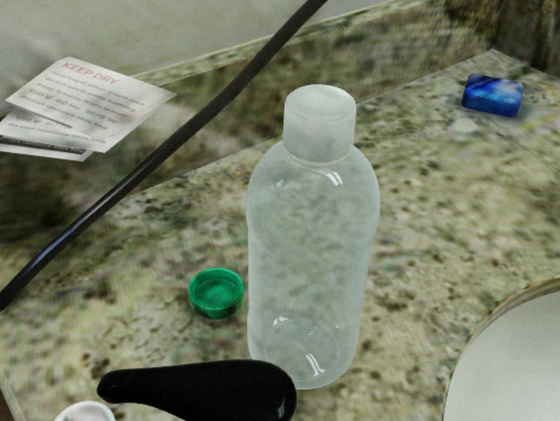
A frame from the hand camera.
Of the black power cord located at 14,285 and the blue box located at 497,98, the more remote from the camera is the blue box.
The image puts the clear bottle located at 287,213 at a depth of 241mm.
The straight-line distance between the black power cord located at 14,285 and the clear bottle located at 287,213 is 199mm.
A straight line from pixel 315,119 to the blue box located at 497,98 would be 354mm long.
